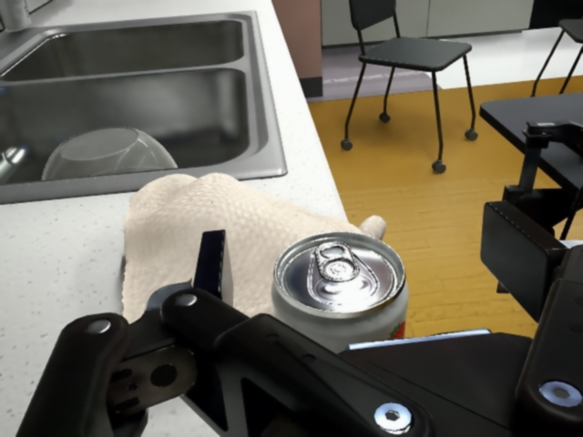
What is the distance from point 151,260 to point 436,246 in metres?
1.617

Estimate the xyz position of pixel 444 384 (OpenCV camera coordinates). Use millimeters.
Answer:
(26, 29, 88)

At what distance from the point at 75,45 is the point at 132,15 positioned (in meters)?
0.179

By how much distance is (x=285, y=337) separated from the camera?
9.2 cm

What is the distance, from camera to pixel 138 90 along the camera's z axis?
84.2cm

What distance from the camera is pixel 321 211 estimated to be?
0.444 meters

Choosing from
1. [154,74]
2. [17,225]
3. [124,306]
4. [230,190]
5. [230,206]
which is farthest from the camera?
[154,74]

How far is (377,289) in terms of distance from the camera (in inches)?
7.88

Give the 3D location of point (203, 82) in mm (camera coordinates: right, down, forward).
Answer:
(-146, -226, 846)

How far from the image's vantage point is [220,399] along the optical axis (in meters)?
0.116

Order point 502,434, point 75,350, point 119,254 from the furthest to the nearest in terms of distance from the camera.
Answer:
1. point 119,254
2. point 75,350
3. point 502,434

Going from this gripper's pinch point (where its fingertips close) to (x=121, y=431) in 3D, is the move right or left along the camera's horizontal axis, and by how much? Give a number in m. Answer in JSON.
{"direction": "left", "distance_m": 0.056}

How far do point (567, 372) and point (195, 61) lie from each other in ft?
3.963

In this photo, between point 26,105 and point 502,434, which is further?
point 26,105

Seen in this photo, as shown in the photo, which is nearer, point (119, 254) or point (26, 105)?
point (119, 254)

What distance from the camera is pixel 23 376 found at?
0.307m

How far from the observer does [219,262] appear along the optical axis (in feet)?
0.442

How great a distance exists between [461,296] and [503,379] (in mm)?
1610

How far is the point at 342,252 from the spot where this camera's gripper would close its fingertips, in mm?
49

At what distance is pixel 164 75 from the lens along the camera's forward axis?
83.5cm

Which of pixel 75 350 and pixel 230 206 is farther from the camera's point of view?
pixel 230 206

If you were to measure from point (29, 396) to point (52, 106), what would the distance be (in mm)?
665

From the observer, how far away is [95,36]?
3.756ft

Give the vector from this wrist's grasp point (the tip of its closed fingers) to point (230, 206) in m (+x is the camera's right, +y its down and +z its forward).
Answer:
(-0.060, -0.012, 0.167)

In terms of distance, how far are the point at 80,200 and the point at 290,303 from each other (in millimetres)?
355

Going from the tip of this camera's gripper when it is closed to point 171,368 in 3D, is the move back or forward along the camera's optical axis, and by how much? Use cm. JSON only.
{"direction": "back", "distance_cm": 6.1}

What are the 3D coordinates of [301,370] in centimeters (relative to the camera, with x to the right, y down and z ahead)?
(0.2, 2.5, 8.4)
